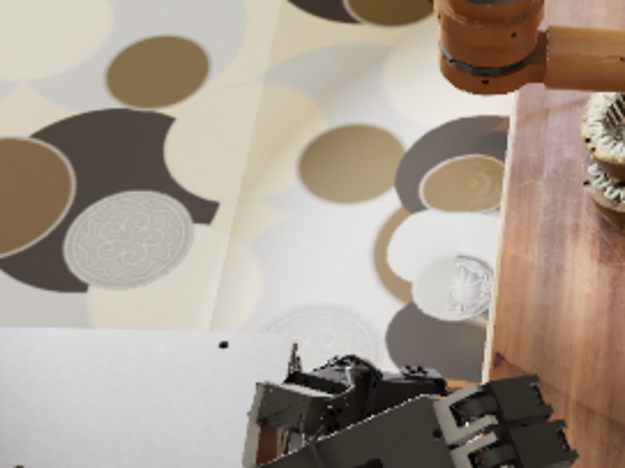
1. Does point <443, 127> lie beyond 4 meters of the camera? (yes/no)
No
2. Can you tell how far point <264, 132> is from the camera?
2.52 meters
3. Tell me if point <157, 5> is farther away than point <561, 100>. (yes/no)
Yes
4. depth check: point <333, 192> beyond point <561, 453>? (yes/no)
Yes
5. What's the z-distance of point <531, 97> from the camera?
1.86 meters
